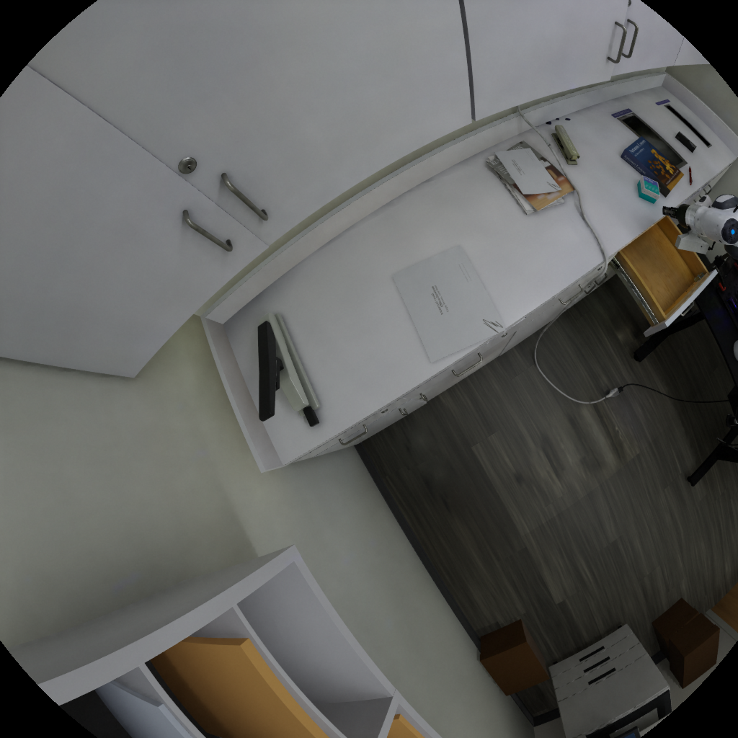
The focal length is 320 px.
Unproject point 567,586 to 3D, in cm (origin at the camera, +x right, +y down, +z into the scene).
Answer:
(119.8, 131.1, 131.8)

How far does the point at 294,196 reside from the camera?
442 mm

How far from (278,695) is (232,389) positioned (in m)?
0.885

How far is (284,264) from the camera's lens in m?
1.025

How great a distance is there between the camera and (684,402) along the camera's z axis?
4.087 ft

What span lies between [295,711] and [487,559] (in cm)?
168.1

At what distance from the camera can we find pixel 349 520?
116.0 cm

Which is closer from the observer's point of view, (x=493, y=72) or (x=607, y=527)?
(x=493, y=72)

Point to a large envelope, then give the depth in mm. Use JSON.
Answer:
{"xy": [456, 295], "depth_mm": 883}

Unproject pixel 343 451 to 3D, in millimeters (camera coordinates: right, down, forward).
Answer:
(-127, 410, 1531)

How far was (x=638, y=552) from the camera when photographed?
47.43 inches

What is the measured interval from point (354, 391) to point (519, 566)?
4.924 feet

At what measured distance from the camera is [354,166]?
1.444 ft

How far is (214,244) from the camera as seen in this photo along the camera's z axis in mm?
438

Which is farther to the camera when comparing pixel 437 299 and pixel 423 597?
pixel 423 597

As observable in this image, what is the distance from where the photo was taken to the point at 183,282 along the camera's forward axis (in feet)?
1.524

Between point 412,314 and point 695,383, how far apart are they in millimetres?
1981

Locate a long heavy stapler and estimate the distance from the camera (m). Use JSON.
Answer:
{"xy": [273, 371], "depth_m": 0.827}
